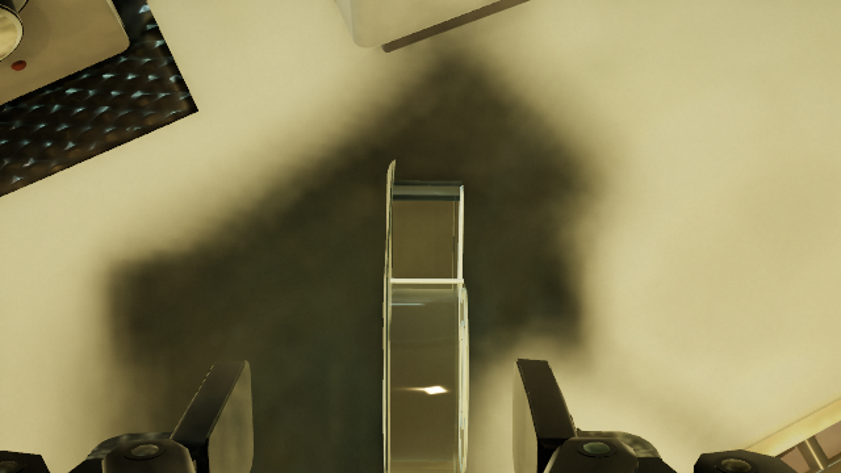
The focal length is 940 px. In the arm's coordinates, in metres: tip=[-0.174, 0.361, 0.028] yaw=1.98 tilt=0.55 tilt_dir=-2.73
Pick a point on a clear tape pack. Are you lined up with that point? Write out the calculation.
Clear tape pack: pixel (418, 239)
Spot straight below the gripper: (396, 442)
Offset right in the image ≈ 0.006 m
Offset up in the image ≈ 0.071 m
Image right, in the arm's axes = (cos(yaw), sin(yaw)) = (cos(1.98), sin(1.98)) = (-0.398, 0.917)
Image up, in the arm's axes = (-sin(yaw), cos(yaw)) = (-0.917, -0.398)
Move = offset right × image right + offset up × image up = 0.006 × (-0.398, 0.917) + 0.071 × (-0.917, -0.398) = (-0.067, -0.023) m
Goal = tip + move = (-0.174, 0.361) + (-0.067, -0.023) = (-0.241, 0.338) m
Length of the move = √((-0.067)² + (-0.023)²) = 0.071 m
Lined up (within 0.02 m)? 0.071 ≥ 0.02, so no
